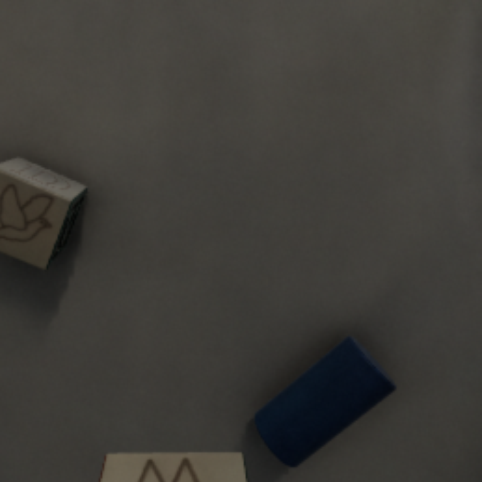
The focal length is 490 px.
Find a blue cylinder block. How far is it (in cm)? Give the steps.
Position in the image: (315, 399)
Opposite edges: (267, 446), (375, 359)
Span in pixels = √((375 − 267)² + (446 − 359)²) = 139 px
True span ≈ 5.9 cm
Distance from the camera = focal length × true span ÷ span in pixels = 490 × 5.9 ÷ 139 = 20.8 cm
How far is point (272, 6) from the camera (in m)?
0.183
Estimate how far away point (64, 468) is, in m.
0.245
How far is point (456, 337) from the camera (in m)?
0.224
